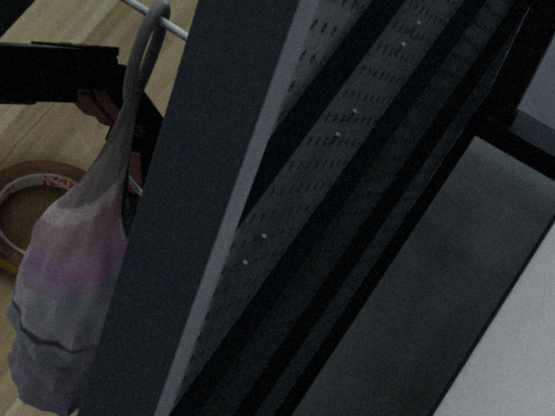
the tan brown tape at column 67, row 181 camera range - 1.53 m
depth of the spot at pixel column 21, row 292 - 1.04 m
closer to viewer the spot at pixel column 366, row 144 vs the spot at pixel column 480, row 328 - the spot at pixel column 366, row 144
